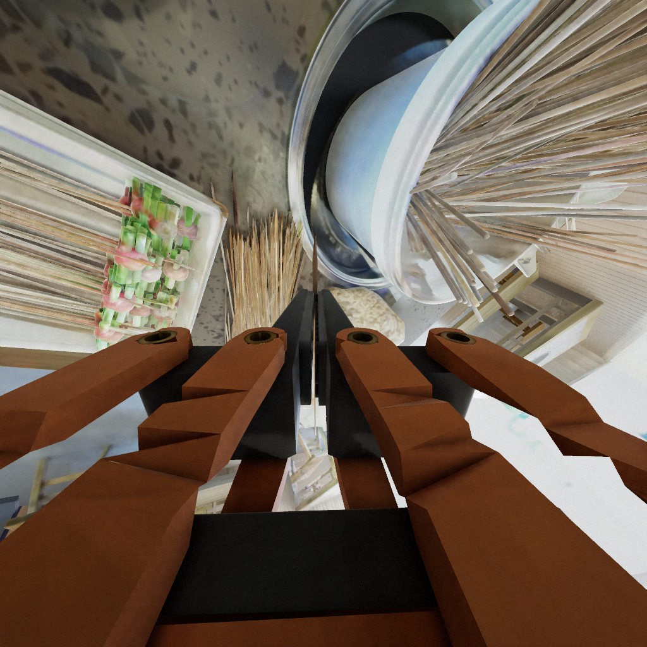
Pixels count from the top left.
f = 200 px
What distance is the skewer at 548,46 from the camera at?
Around 8.4cm.
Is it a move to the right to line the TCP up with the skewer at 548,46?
Yes.
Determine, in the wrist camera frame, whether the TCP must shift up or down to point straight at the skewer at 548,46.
Up.
